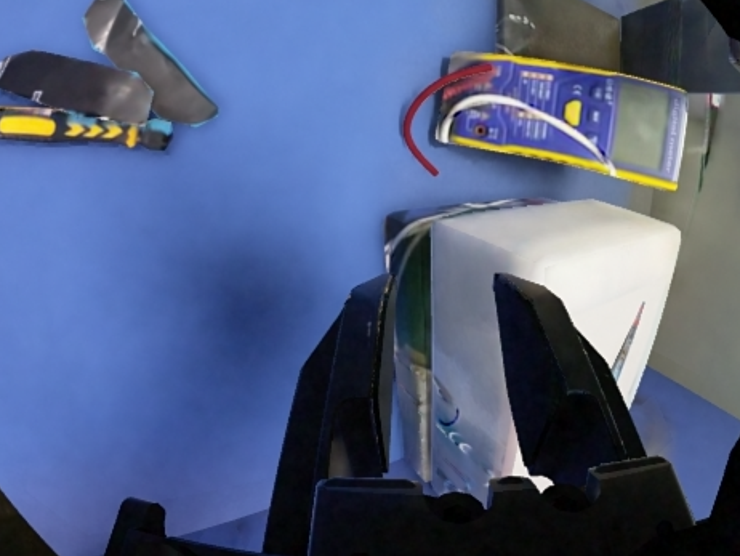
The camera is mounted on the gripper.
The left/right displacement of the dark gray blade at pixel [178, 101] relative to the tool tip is twelve centimetres to the left.
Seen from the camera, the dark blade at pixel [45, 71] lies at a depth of ten centimetres.
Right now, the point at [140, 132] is sixteen centimetres from the gripper tips.
